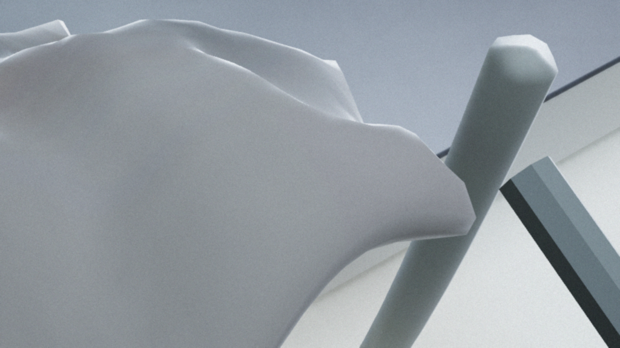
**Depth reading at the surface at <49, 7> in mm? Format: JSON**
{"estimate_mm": 479}

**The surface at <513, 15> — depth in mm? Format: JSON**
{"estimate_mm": 519}

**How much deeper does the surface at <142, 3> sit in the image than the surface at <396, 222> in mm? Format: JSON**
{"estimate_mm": 257}

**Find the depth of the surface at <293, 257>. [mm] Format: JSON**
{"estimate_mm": 221}

